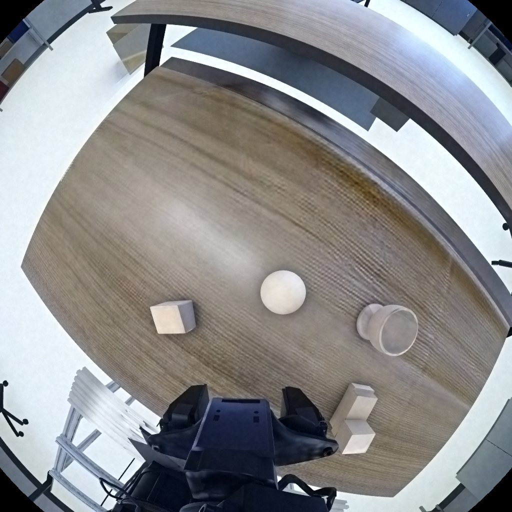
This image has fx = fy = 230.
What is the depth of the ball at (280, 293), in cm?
21.0
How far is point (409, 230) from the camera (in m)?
0.241
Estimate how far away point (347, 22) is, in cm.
12.1
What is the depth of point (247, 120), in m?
0.252
